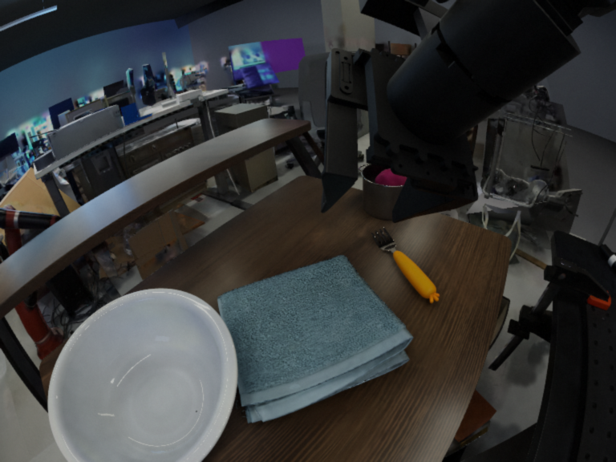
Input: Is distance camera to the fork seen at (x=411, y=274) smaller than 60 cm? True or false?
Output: True.
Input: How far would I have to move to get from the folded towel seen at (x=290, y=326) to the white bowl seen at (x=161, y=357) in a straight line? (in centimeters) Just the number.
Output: 16
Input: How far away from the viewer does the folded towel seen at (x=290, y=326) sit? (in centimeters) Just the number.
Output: 28
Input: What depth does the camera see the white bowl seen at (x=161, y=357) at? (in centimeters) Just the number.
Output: 27
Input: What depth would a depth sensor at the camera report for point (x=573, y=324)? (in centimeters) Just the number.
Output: 21
